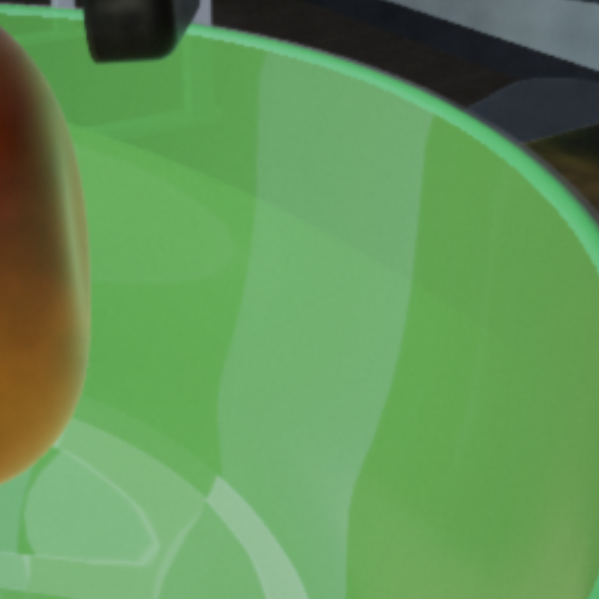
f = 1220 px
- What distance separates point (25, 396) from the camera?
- 4.5 inches
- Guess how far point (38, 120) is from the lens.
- 4.6 inches
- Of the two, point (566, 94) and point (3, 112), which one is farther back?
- point (566, 94)
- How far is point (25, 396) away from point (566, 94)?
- 66.8 inches
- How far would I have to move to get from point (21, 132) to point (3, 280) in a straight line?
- 0.6 inches
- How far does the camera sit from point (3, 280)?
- 4.2 inches
